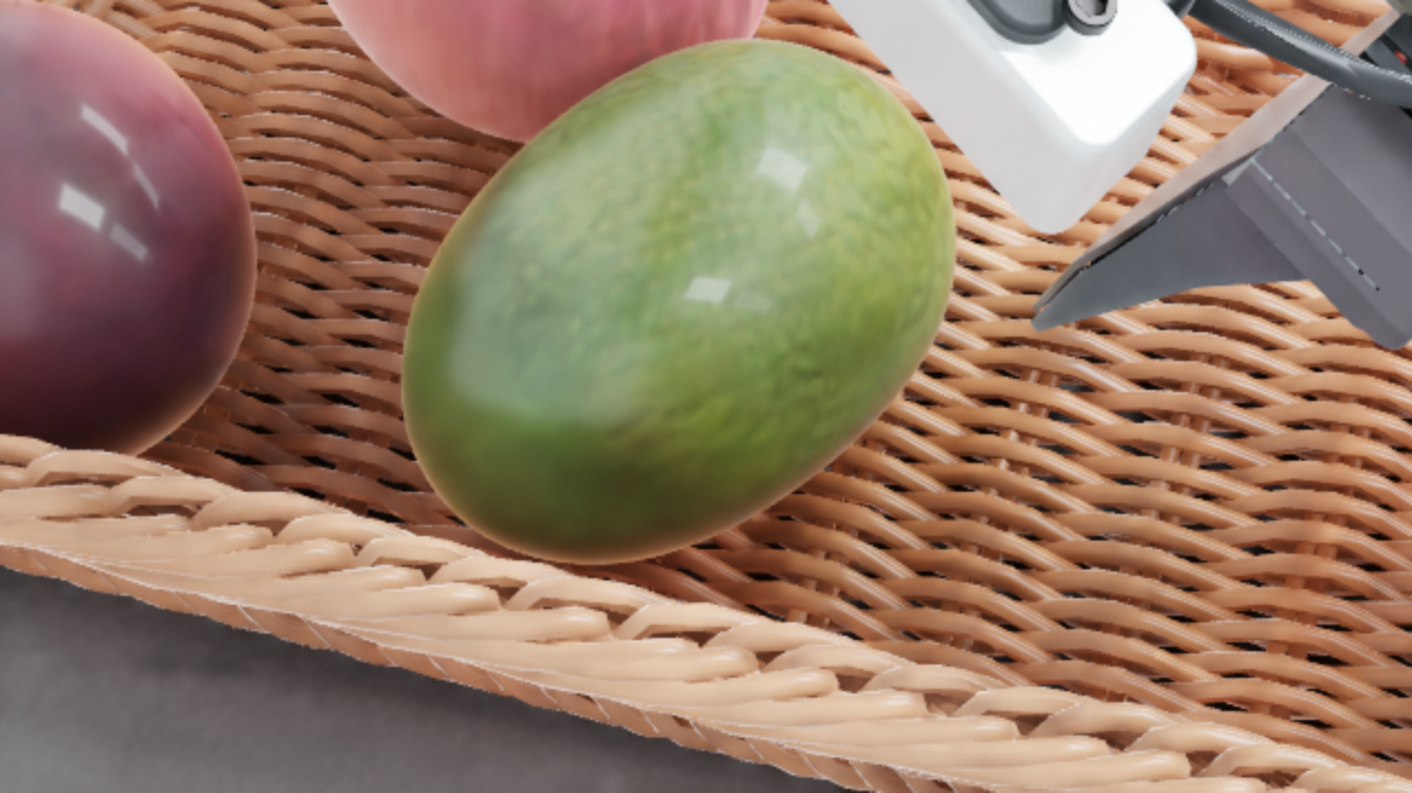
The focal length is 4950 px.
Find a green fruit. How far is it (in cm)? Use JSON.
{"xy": [721, 173], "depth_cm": 65.4}
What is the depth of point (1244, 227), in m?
0.580
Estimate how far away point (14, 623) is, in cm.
68.6
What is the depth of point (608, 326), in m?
0.643
